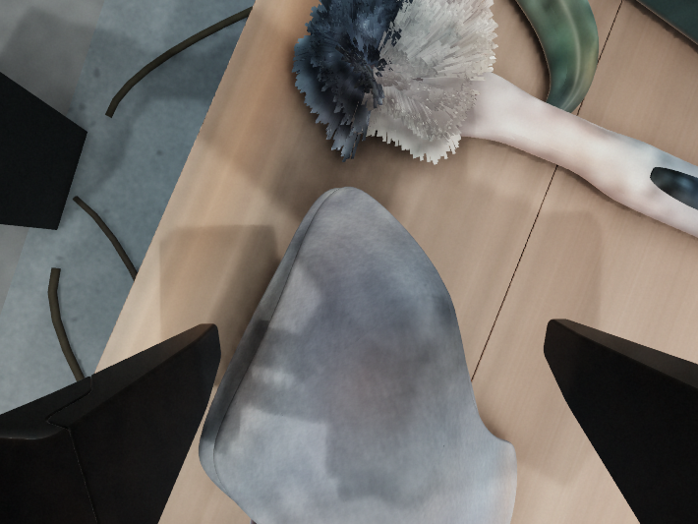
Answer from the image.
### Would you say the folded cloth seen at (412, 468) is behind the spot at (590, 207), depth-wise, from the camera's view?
nope

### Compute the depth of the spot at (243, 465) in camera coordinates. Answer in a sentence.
The camera sees the spot at (243, 465) at a depth of 0.126 metres.

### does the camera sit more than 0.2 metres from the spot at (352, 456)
nope

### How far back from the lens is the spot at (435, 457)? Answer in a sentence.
Looking through the camera, the spot at (435, 457) is about 0.127 metres away.

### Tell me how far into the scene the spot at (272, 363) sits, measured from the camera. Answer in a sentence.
The estimated depth of the spot at (272, 363) from the camera is 0.129 metres.

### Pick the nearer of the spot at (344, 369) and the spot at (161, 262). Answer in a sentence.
Of the spot at (161, 262) and the spot at (344, 369), the one nearer the lens is the spot at (344, 369).

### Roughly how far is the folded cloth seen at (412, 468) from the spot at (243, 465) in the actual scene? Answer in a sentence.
The distance from the folded cloth seen at (412, 468) to the spot at (243, 465) is 0.052 metres.

